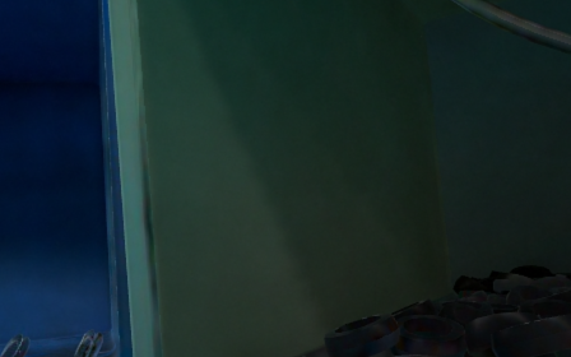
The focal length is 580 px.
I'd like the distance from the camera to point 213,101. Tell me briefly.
Close to 24.7 centimetres.

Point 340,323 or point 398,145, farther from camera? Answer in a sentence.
The more distant is point 398,145.

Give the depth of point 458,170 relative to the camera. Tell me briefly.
Somewhere near 54.2 centimetres.

